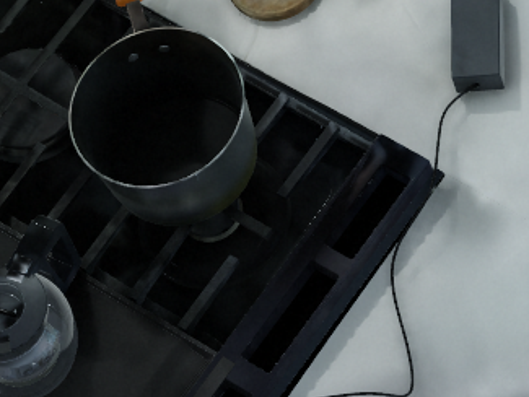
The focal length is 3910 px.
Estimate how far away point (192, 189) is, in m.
3.671
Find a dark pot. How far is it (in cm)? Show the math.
Location: (148, 134)
Edges: (68, 124), (193, 31)
Apparent size = √((193 − 68)² + (124 − 31)²) = 156 px
Physical size ≈ 14.9 cm
Distance from the camera = focal length × physical size / apparent size = 3910 × 14.9 / 156 = 373.5 cm
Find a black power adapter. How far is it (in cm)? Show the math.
Location: (469, 5)
Edges: (451, 35), (504, 35)
Apparent size = 504 − 451 = 53 px
Physical size ≈ 5.1 cm
Distance from the camera = focal length × physical size / apparent size = 3910 × 5.1 / 53 = 376.2 cm
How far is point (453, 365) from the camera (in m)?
3.655
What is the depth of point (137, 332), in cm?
371.1
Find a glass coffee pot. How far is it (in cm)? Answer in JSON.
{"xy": [21, 309], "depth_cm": 365.1}
